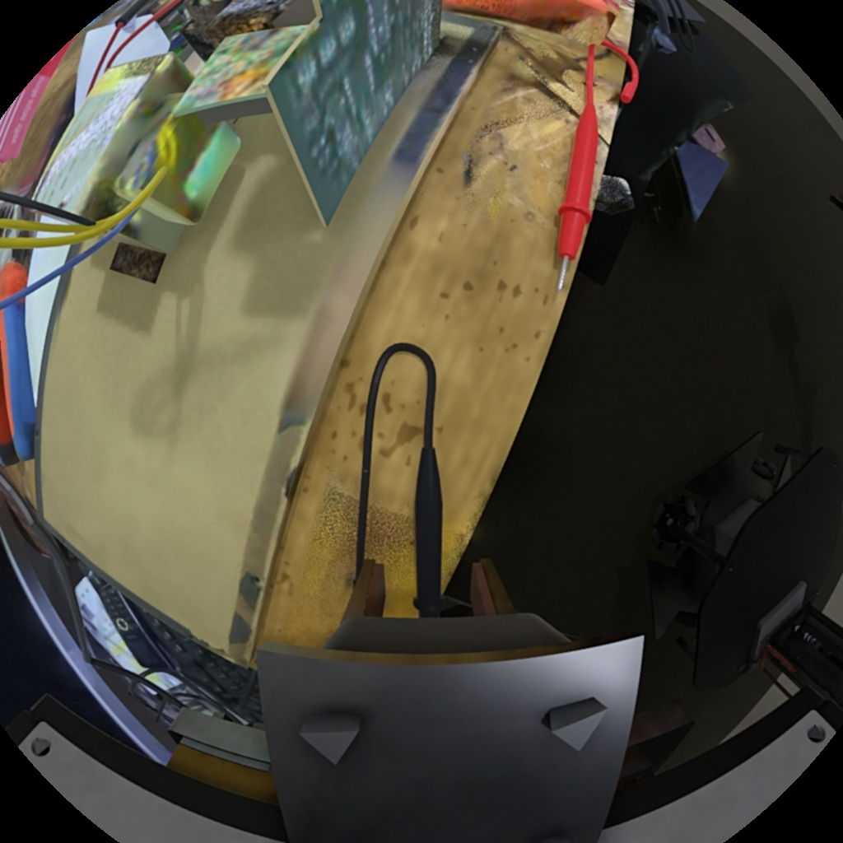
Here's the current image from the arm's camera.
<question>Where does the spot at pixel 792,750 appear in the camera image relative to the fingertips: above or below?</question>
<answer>below</answer>
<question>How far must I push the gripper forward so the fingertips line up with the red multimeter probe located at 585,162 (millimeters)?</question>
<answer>17 mm</answer>
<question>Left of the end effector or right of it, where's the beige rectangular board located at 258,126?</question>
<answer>left</answer>
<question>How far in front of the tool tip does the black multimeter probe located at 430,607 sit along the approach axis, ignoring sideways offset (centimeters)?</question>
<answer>1.5 cm</answer>
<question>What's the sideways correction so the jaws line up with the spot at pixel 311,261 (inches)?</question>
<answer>left by 1.7 in</answer>
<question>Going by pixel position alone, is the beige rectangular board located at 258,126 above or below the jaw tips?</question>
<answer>above</answer>
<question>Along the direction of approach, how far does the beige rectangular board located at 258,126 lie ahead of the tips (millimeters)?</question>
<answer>14 mm</answer>
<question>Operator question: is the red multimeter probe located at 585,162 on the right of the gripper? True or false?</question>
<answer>true</answer>
